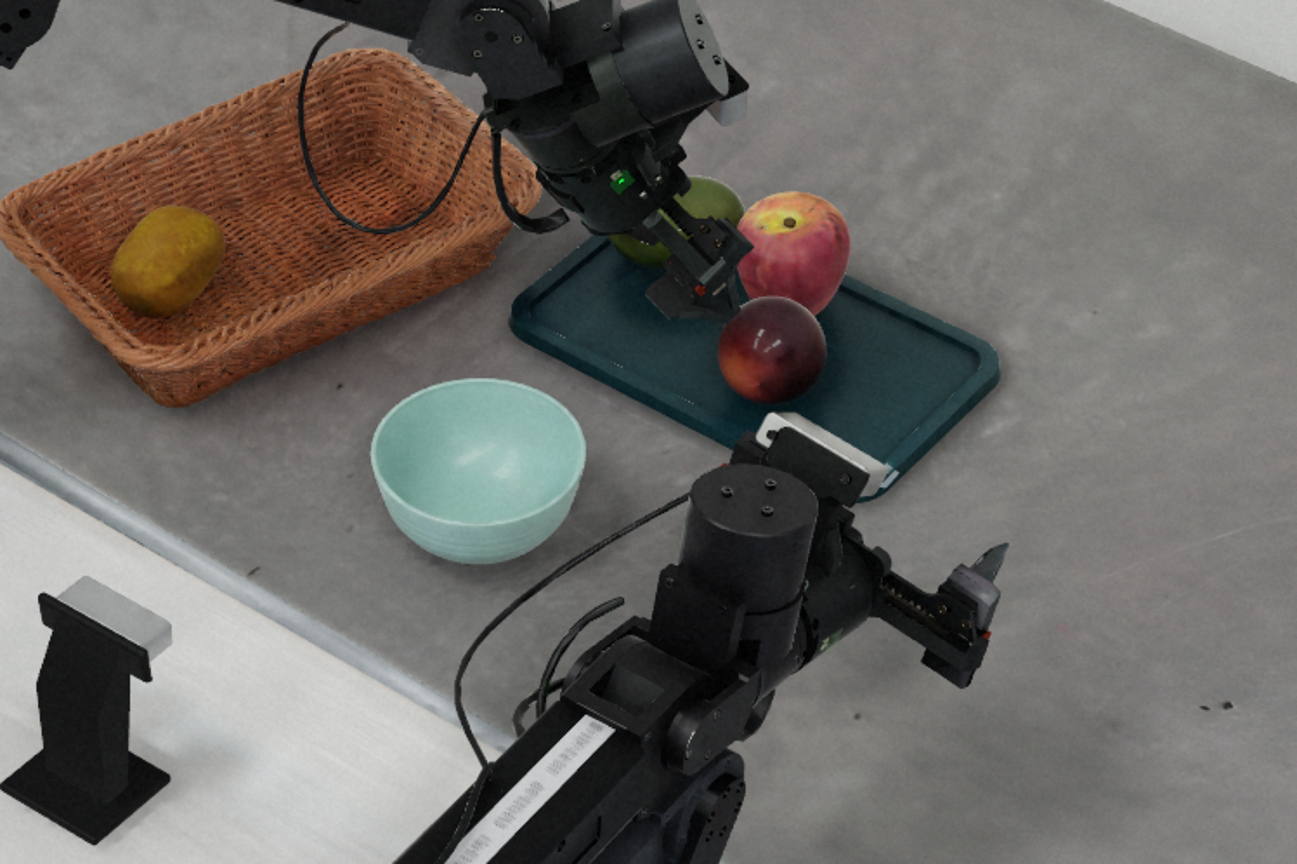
1. How wide do my fingers need to spread to hold the golden yellow fruit at column 144, row 280? Measure in feet.
Around 0.2 feet
2. Looking at the teal bowl, how wide is it? Measure in feet.
Around 0.4 feet
